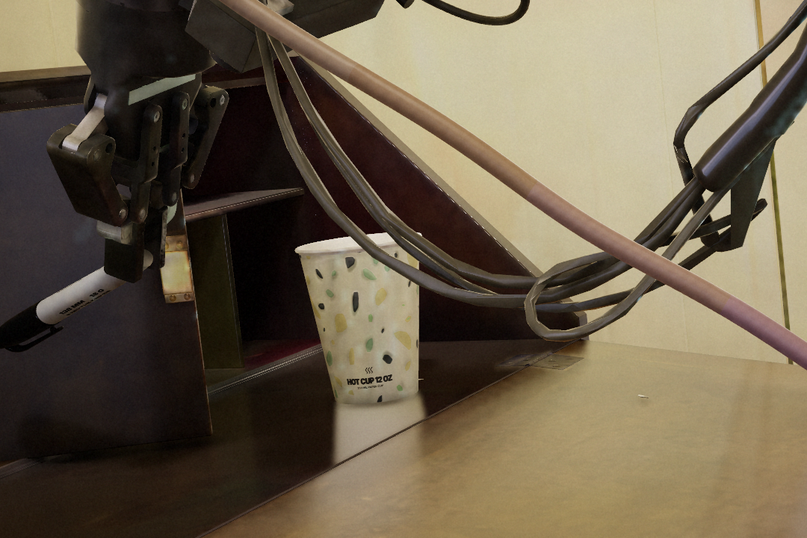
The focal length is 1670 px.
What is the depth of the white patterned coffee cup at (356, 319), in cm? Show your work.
Physical span ≈ 7.3 cm
Opposite edges: (318, 330), (419, 303)
Span in pixels = √((419 − 318)² + (330 − 303)²) = 105 px
Distance from the camera = focal length × physical span / span in pixels = 1670 × 7.3 / 105 = 116.1 cm
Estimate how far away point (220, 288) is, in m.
1.328
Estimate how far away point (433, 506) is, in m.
0.917
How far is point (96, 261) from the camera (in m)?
1.069
